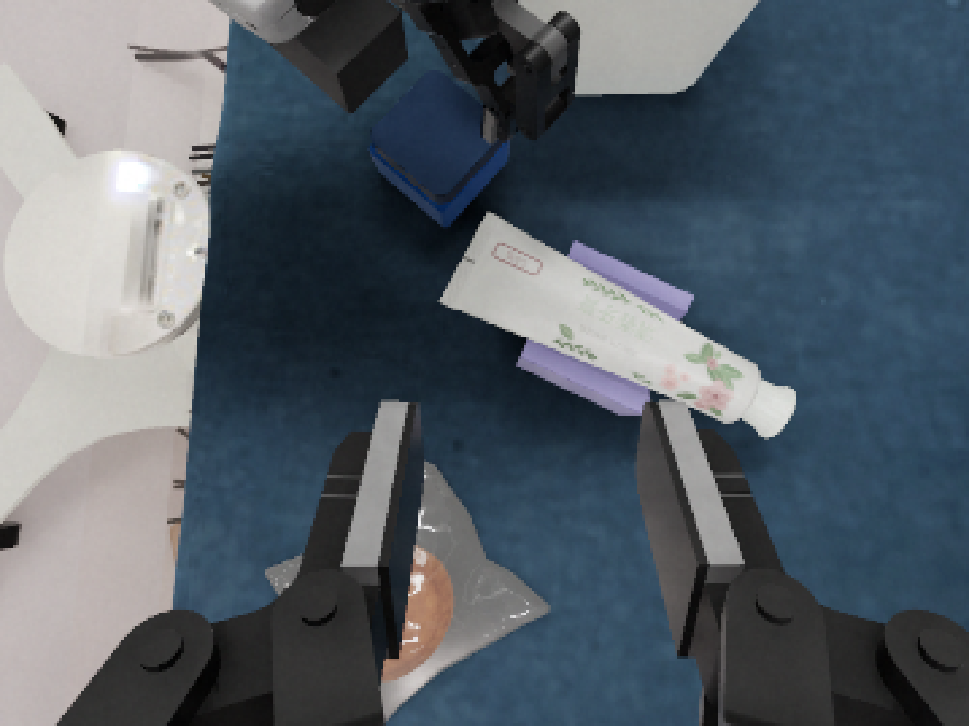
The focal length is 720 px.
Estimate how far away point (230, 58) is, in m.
0.49
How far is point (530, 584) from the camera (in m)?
0.43
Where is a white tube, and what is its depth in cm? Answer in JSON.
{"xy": [624, 330], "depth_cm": 38.1}
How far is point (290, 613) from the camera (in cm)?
9.3
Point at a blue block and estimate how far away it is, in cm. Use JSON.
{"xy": [457, 165], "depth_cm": 42.0}
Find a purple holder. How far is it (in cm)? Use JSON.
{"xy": [560, 371], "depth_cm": 38.3}
